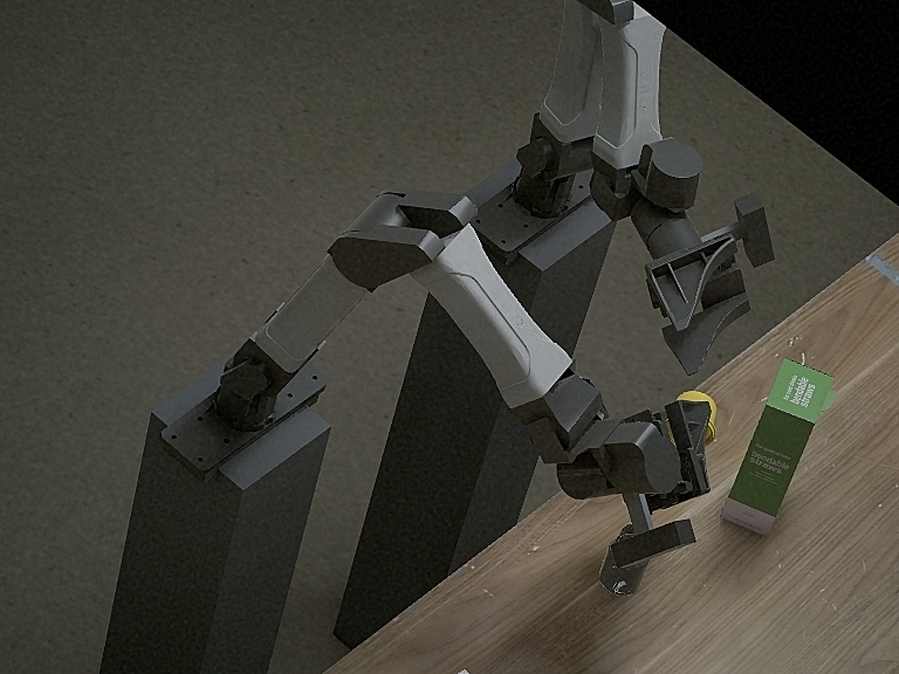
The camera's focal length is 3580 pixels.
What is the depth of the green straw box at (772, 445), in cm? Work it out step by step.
Physical size ≈ 5.6 cm
Opposite edges: (752, 437), (801, 457)
Size in the image = √((801 - 752)² + (457 - 437)²) = 53 px
Depth = focal length × physical size / size in the image = 3580 × 5.6 / 53 = 378.3 cm
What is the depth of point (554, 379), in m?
3.570
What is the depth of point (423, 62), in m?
5.560
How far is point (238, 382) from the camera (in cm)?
378.9
